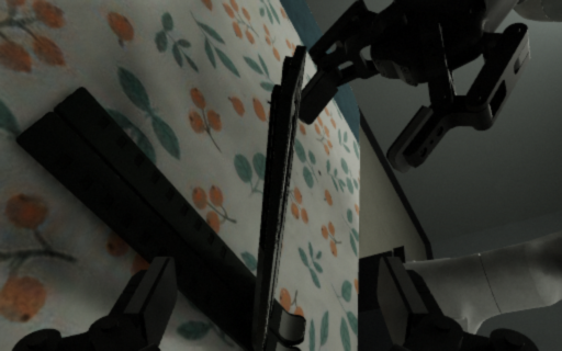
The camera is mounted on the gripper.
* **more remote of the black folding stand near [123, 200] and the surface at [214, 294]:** The surface at [214, 294].
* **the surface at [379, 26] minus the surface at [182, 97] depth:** -74 mm.
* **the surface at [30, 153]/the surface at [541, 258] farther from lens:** The surface at [541, 258].
